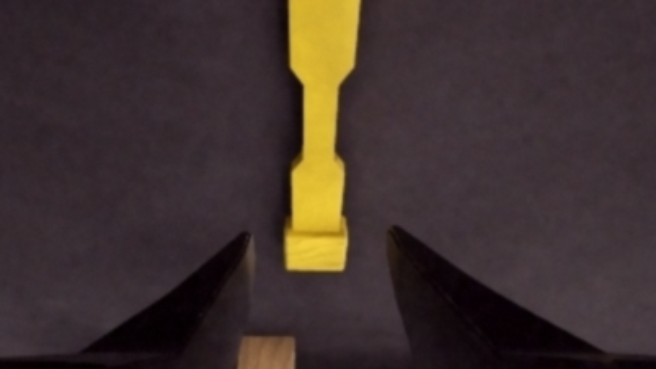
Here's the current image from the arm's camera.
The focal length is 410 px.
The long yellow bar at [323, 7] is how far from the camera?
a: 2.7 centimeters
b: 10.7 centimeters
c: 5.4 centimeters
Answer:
b
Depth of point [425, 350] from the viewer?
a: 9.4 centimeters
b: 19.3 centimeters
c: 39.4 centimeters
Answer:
a
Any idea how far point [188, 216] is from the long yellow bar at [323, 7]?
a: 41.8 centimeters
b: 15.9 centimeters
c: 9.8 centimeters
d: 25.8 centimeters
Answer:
c
